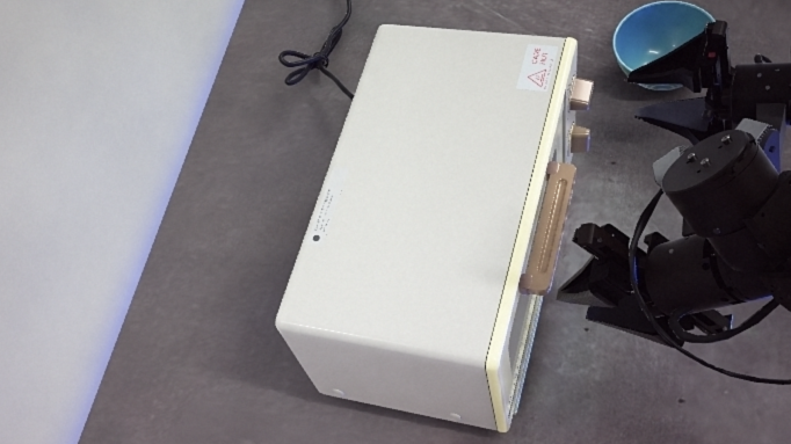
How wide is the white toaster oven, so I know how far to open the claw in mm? 231
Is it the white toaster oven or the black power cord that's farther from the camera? black power cord
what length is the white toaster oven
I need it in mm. 388
